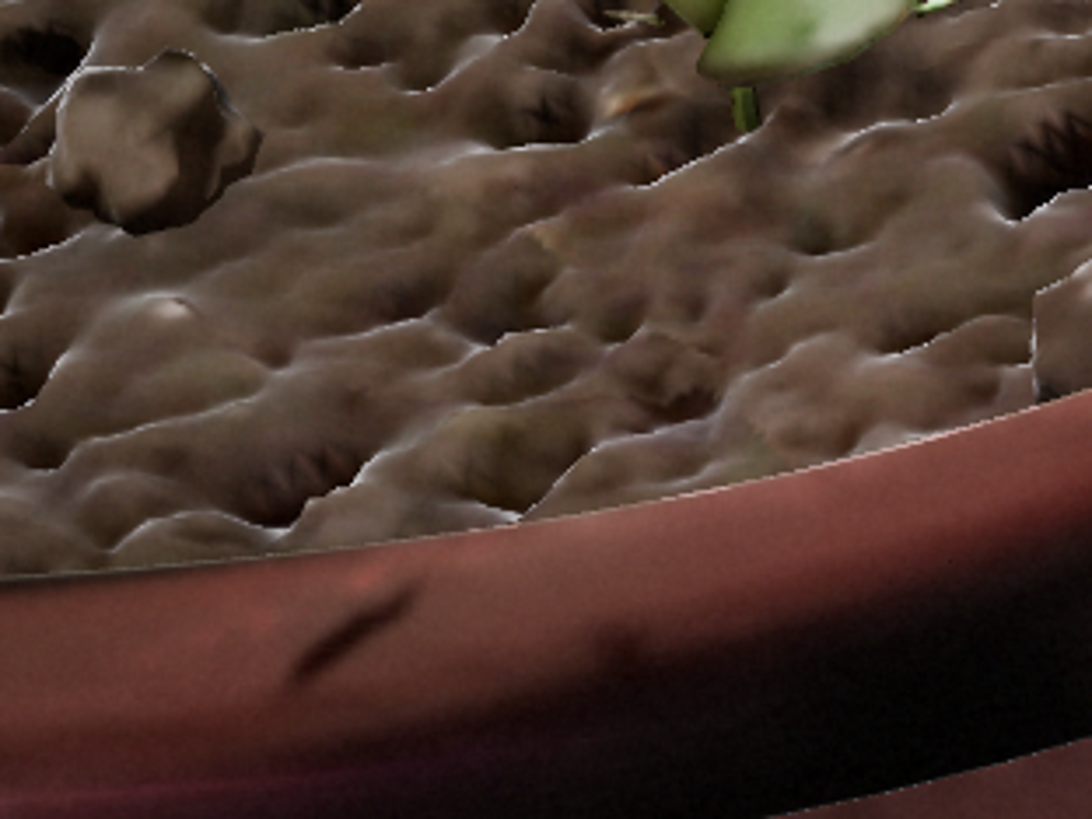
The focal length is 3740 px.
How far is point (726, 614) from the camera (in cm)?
18.5
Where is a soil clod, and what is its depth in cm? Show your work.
Location: (117, 148)
Edges: (68, 206), (216, 79)
Size in the image = sqrt((216 - 68)^2 + (206 - 79)^2) = 195 px
Real size ≈ 1.5 cm
Distance from the camera = focal length * real size / size in the image = 3740 * 1.5 / 195 = 28.8 cm
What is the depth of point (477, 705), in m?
0.185
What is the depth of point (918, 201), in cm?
28.4
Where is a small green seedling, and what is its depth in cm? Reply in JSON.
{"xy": [789, 15], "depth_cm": 29.1}
